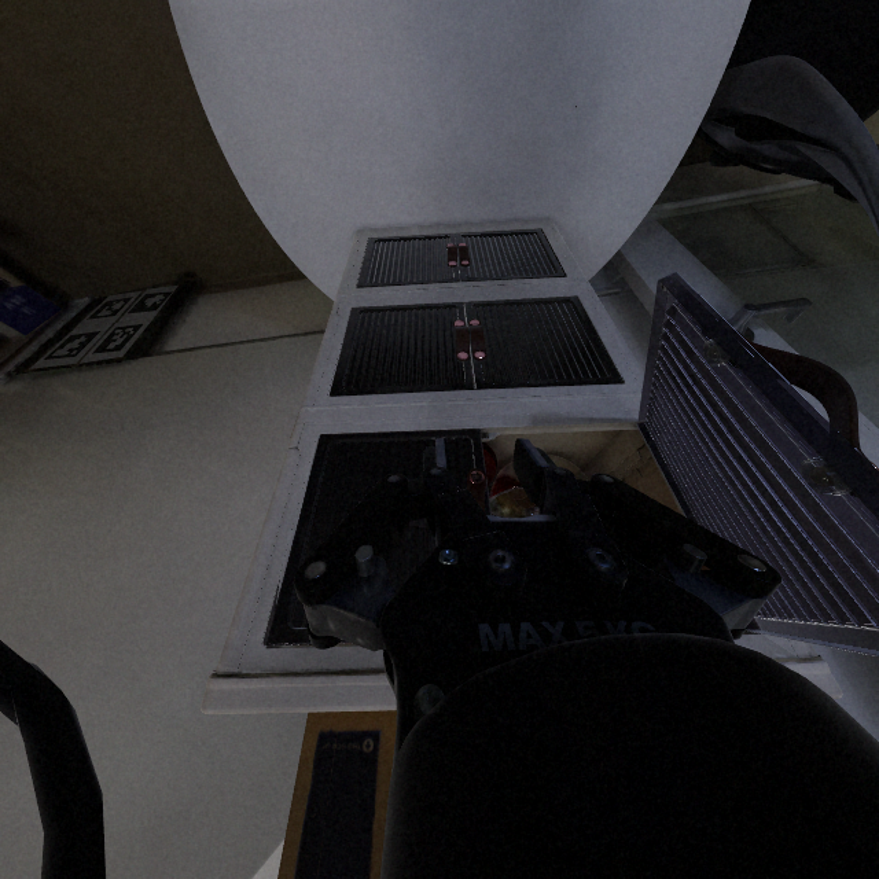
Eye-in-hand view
> What is the current distance between the fingertips and the cabinet tier located at (x=556, y=346), in mm?
316 mm
> Left or right of the claw is point (x=316, y=422)?
Left
> left or right of the gripper, point (x=414, y=396)?
Left
> how far ahead along the gripper direction is point (x=414, y=396)
I need it in mm.
194 mm
